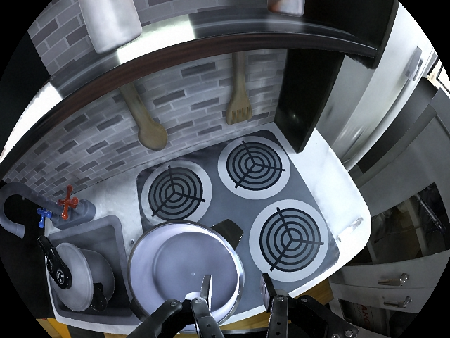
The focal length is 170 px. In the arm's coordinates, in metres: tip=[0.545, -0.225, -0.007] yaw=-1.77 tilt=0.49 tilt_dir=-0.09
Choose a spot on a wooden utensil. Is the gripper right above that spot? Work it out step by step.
Wooden utensil: at (241, 103)
Where the gripper would land: (236, 276)
Error right in the image ≈ 0.015 m
Error up in the image ≈ 0.228 m
Image right, in the arm's axes = (cos(yaw), sin(yaw)) = (cos(-1.77), sin(-1.77)) = (-0.198, -0.980)
Image up, in the arm's axes = (-sin(yaw), cos(yaw)) = (0.980, -0.198)
Move = error right * image right + error up * image up = 0.015 * (-0.198, -0.980) + 0.228 * (0.980, -0.198) = (0.220, -0.060) m
Goal = tip + move = (0.545, -0.225) + (0.220, -0.060) = (0.765, -0.285) m
Distance to move = sqrt(0.220^2 + (-0.060)^2) = 0.228 m
Lined up (within 0.02 m)? 0.228 >= 0.02, so no
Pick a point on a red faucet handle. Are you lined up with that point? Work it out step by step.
Red faucet handle: at (69, 202)
Where the gripper would land: (236, 276)
Error right in the image ≈ -0.258 m
Error up in the image ≈ 0.071 m
Image right, in the arm's axes = (cos(yaw), sin(yaw)) = (cos(-1.77), sin(-1.77)) = (-0.198, -0.980)
Image up, in the arm's axes = (-sin(yaw), cos(yaw)) = (0.980, -0.198)
Move = error right * image right + error up * image up = -0.258 * (-0.198, -0.980) + 0.071 * (0.980, -0.198) = (0.121, 0.239) m
Goal = tip + move = (0.545, -0.225) + (0.121, 0.239) = (0.666, 0.014) m
Distance to move = sqrt(0.121^2 + 0.239^2) = 0.268 m
Lined up (within 0.02 m)? 0.268 >= 0.02, so no
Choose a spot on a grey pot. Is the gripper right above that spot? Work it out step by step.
Grey pot: at (104, 271)
Where the gripper would land: (236, 276)
Error right in the image ≈ -0.237 m
Error up in the image ≈ -0.030 m, after correcting for the viewing angle (in raw pixels, the point is above the landing spot)
Image right, in the arm's axes = (cos(yaw), sin(yaw)) = (cos(-1.77), sin(-1.77)) = (-0.198, -0.980)
Image up, in the arm's axes = (-sin(yaw), cos(yaw)) = (0.980, -0.198)
Move = error right * image right + error up * image up = -0.237 * (-0.198, -0.980) + (-0.030) * (0.980, -0.198) = (0.018, 0.238) m
Goal = tip + move = (0.545, -0.225) + (0.018, 0.238) = (0.563, 0.013) m
Distance to move = sqrt(0.018^2 + 0.238^2) = 0.239 m
Lined up (within 0.02 m)? 0.239 >= 0.02, so no
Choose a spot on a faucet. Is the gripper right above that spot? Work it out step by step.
Faucet: at (54, 205)
Where the gripper would land: (236, 276)
Error right in the image ≈ -0.303 m
Error up in the image ≈ 0.059 m
Image right, in the arm's axes = (cos(yaw), sin(yaw)) = (cos(-1.77), sin(-1.77)) = (-0.198, -0.980)
Image up, in the arm's axes = (-sin(yaw), cos(yaw)) = (0.980, -0.198)
Move = error right * image right + error up * image up = -0.303 * (-0.198, -0.980) + 0.059 * (0.980, -0.198) = (0.118, 0.285) m
Goal = tip + move = (0.545, -0.225) + (0.118, 0.285) = (0.663, 0.060) m
Distance to move = sqrt(0.118^2 + 0.285^2) = 0.308 m
Lined up (within 0.02 m)? 0.308 >= 0.02, so no
